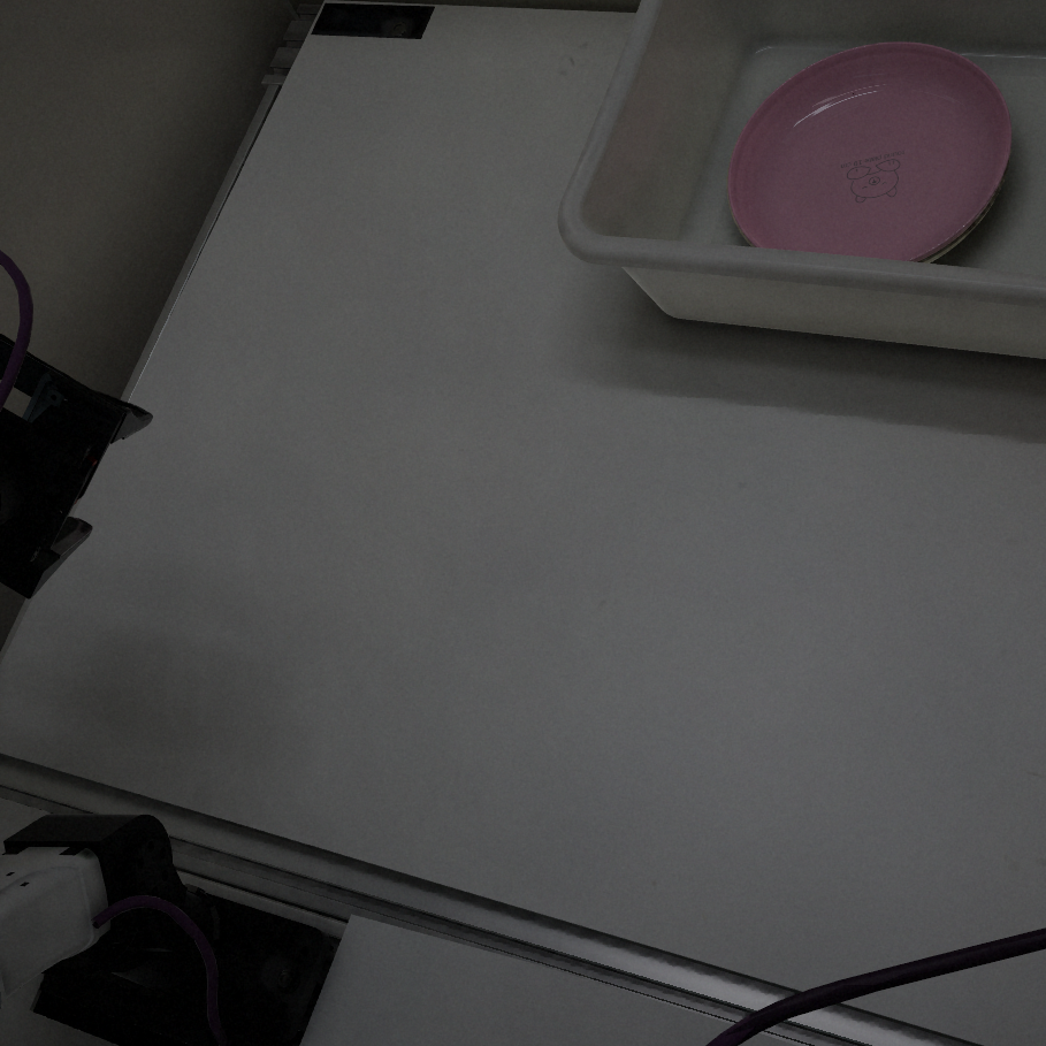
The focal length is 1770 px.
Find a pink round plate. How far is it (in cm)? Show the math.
Pixel: (795, 178)
Edges: (738, 136), (1007, 160)
Apparent size = √((1007 − 738)² + (160 − 136)²) = 270 px
Real size ≈ 19.4 cm
Distance = focal length × real size ÷ apparent size = 1770 × 19.4 ÷ 270 = 127.2 cm
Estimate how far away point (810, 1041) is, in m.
1.021
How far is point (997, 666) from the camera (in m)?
1.066
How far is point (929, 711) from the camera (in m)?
1.066
